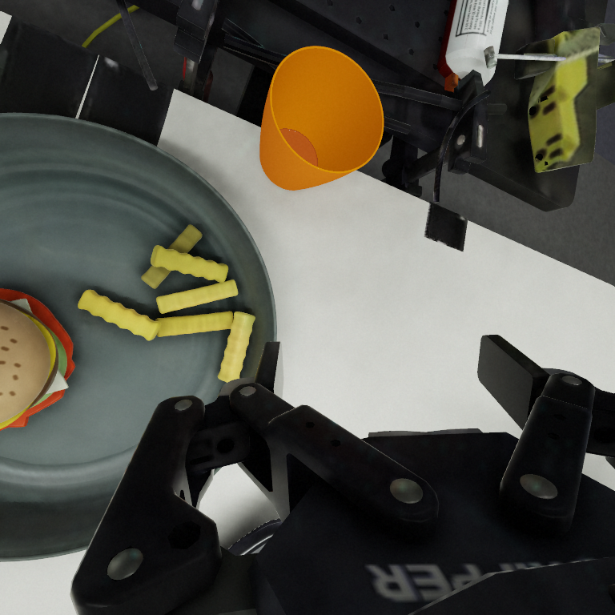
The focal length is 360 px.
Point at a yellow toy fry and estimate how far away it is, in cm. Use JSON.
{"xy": [175, 326], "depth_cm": 24.9}
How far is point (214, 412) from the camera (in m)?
0.11
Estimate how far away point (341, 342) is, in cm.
31.4
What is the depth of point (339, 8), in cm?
27.6
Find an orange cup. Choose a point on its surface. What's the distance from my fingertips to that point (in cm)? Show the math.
Where the fingertips would meet: at (375, 346), depth: about 17.0 cm
Orange cup: at (334, 119), depth: about 27.5 cm
Ahead = object depth - fingertip depth = 27.5 - 17.0 = 10.5 cm
Right of the fingertips: about -1.1 cm
Down from the fingertips: about -16.0 cm
Distance = sqrt(ahead^2 + right^2 + down^2) = sqrt(10.5^2 + (-1.1)^2 + (-16.0)^2) = 19.2 cm
